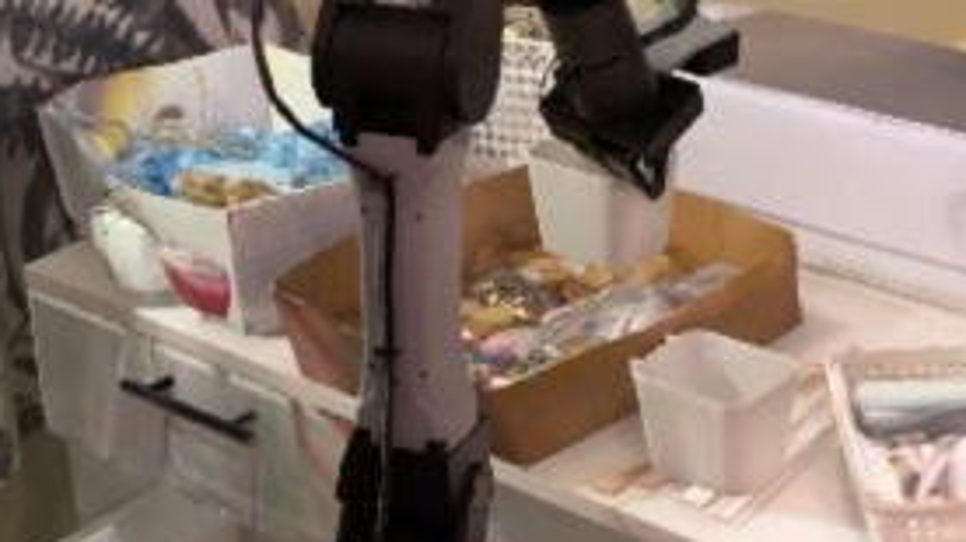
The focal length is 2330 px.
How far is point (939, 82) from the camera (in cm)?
185.7
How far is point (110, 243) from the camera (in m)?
1.906
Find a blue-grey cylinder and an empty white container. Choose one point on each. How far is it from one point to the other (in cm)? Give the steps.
Blue-grey cylinder: at (908, 407), depth: about 160.3 cm
Empty white container: at (687, 403), depth: about 155.5 cm
Difference across the image: about 16.0 cm
Depth difference = 160.3 - 155.5 = 4.8 cm
Distance = sqrt(difference across the image^2 + depth difference^2) = sqrt(16.0^2 + 4.8^2) = 16.7 cm
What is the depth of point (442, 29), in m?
1.266
